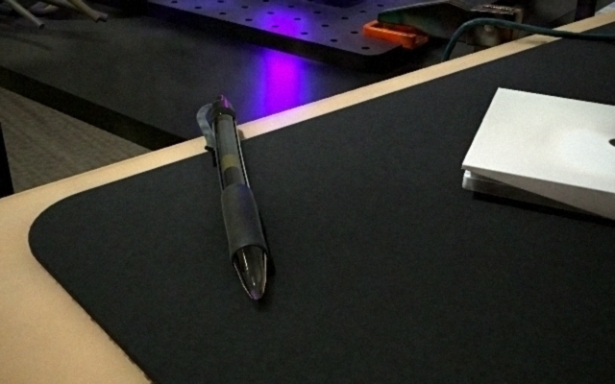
(1) I need to know if point (x=456, y=312) is closer than 10 cm to the camera. Answer in JSON.
Solution: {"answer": false}
(2) Find the distance between the white box at (x=571, y=139) and the camera. Use cm. Answer in JSON.
Solution: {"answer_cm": 27.5}
(3) In this image, is point (x=595, y=378) over 7.9 cm away from the camera? Answer in JSON.
Solution: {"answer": true}
(4) Give an estimate of the distance between point (x=275, y=81) and the pen at (x=244, y=220). Use cm. Answer in JSON.
Solution: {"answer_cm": 24.8}
(5) In this picture, how far from the camera is the pen at (x=244, y=220)? Use cm. Answer in JSON.
Solution: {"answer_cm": 22.1}
(6) Distance, point (x=595, y=378) to the white box at (x=571, y=139)? Use cm. Answer in JSON.
Solution: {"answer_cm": 12.0}
(7) Say the depth of point (x=275, y=81). Use cm. Answer in JSON.
Solution: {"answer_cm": 45.6}
